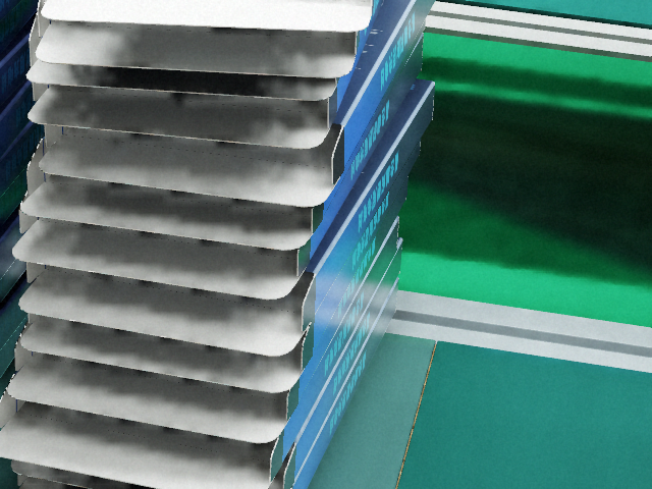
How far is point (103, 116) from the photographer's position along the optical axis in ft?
2.217

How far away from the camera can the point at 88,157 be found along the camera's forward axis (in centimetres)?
68.9

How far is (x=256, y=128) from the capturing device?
67.0 cm

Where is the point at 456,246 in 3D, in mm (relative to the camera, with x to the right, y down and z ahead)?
(58, 1, 960)

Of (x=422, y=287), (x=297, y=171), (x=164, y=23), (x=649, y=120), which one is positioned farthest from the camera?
(x=649, y=120)

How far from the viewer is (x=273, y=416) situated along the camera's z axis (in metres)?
0.711

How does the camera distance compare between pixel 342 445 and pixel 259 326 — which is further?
pixel 342 445

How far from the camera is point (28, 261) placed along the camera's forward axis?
0.696 meters

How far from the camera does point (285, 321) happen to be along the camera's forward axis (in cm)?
70.0

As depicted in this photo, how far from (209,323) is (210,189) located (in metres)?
0.051

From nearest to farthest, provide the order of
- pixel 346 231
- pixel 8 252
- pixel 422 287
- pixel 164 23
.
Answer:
pixel 164 23, pixel 346 231, pixel 8 252, pixel 422 287

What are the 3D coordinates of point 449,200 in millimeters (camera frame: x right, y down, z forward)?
(57, -21, 1002)

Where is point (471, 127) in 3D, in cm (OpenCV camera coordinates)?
(7.3, -5.8, 107.8)

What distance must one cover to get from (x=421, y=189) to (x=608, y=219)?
0.289ft

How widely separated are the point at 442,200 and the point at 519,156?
0.224 feet

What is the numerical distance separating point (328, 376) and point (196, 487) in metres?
0.085

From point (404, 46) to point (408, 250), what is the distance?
0.207 m

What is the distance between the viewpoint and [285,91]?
651mm

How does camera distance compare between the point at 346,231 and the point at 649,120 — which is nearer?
the point at 346,231

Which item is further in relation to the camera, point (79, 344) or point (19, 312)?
point (19, 312)

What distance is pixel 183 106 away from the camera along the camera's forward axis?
2.247 ft

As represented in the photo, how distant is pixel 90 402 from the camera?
0.712m

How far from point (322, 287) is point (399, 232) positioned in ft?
0.862
